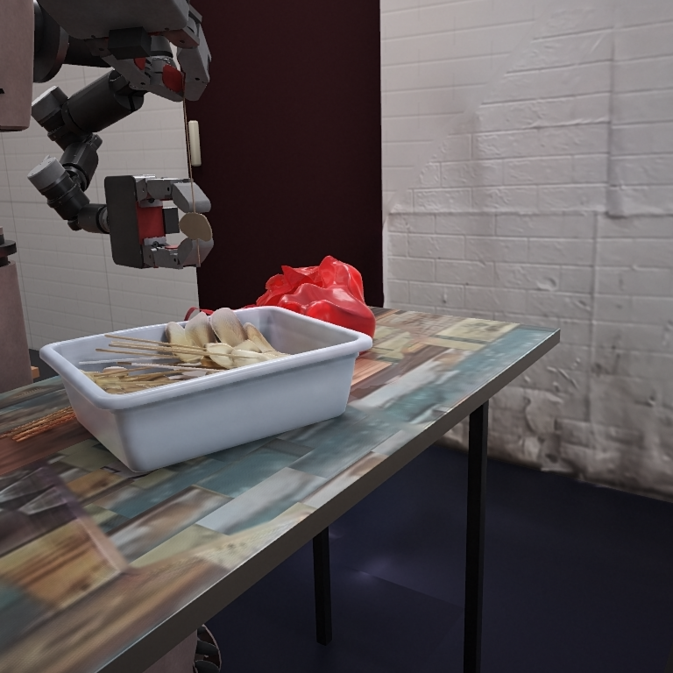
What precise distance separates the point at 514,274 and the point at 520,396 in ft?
1.259

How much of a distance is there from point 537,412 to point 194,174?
62.63 inches

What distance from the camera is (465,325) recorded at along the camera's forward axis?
1.210 meters

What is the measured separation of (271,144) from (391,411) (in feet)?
6.238

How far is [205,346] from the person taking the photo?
2.792 ft

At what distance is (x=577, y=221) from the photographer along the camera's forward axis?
77.37 inches

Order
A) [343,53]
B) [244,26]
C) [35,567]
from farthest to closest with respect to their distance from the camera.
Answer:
[244,26] > [343,53] > [35,567]

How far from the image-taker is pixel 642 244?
188.2 cm

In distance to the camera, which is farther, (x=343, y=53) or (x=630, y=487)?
(x=343, y=53)

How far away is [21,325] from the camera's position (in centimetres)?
106.4

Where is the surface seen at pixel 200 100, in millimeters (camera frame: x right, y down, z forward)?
(-519, -900, 2669)

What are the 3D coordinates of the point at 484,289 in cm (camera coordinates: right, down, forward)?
(45.9, -14.6, 217.5)

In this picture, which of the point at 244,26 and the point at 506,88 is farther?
the point at 244,26

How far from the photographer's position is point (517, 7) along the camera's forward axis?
6.322ft

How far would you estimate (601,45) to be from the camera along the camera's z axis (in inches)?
71.98

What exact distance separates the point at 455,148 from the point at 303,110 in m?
0.599

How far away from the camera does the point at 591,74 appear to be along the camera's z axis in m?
1.858

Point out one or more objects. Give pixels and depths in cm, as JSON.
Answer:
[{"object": "filled skewer", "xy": [248, 357], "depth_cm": 81.0}, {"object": "food slice", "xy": [198, 224], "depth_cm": 95.6}]
